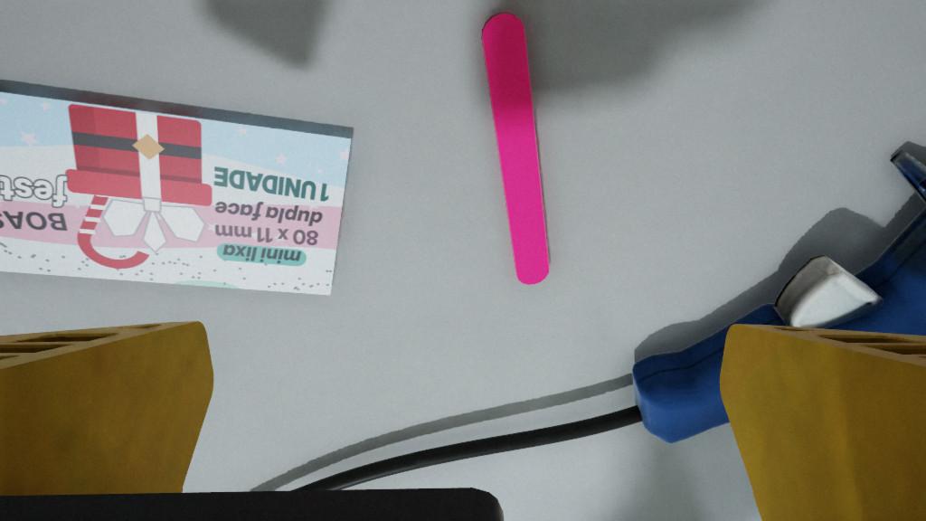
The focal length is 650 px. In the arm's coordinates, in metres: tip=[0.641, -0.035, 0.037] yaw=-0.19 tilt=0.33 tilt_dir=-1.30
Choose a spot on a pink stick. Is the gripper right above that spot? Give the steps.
Pink stick: at (505, 90)
Spot straight below the gripper: (430, 189)
Gap right in the picture ≈ 0.018 m
Gap up in the picture ≈ 0.027 m
Picture right, in the arm's axes = (cos(yaw), sin(yaw)) = (cos(-0.19), sin(-0.19)) = (0.982, -0.189)
Picture up, in the arm's axes = (-sin(yaw), cos(yaw)) = (0.189, 0.982)
Move = gap right × picture right + gap up × picture up = 0.018 × (0.982, -0.189) + 0.027 × (0.189, 0.982) = (0.023, 0.023) m
Goal = tip + move = (0.641, -0.035) + (0.023, 0.023) = (0.664, -0.012) m
Length of the move = √(0.023² + 0.023²) = 0.033 m
Lined up (within 0.02 m)? 0.033 ≥ 0.02, so no
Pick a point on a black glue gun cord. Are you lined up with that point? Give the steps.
Black glue gun cord: at (549, 433)
Spot straight below the gripper: (430, 189)
Gap right in the picture ≈ 0.038 m
Gap up in the picture ≈ -0.096 m
Picture right, in the arm's axes = (cos(yaw), sin(yaw)) = (cos(-0.19), sin(-0.19)) = (0.982, -0.189)
Picture up, in the arm's axes = (-sin(yaw), cos(yaw)) = (0.189, 0.982)
Move = gap right × picture right + gap up × picture up = 0.038 × (0.982, -0.189) + (-0.096) × (0.189, 0.982) = (0.019, -0.101) m
Goal = tip + move = (0.641, -0.035) + (0.019, -0.101) = (0.660, -0.136) m
Length of the move = √(0.019² + (-0.101)²) = 0.103 m
Lined up (within 0.02 m)? 0.103 ≥ 0.02, so no
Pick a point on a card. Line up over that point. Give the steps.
Card: at (148, 184)
Spot straight below the gripper: (430, 189)
Gap right in the picture ≈ -0.069 m
Gap up in the picture ≈ 0.008 m
Picture right, in the arm's axes = (cos(yaw), sin(yaw)) = (cos(-0.19), sin(-0.19)) = (0.982, -0.189)
Picture up, in the arm's axes = (-sin(yaw), cos(yaw)) = (0.189, 0.982)
Move = gap right × picture right + gap up × picture up = -0.069 × (0.982, -0.189) + 0.008 × (0.189, 0.982) = (-0.066, 0.021) m
Goal = tip + move = (0.641, -0.035) + (-0.066, 0.021) = (0.575, -0.014) m
Length of the move = √((-0.066)² + 0.021²) = 0.069 m
Lined up already (within 0.02 m)? 0.069 ≥ 0.02, so no
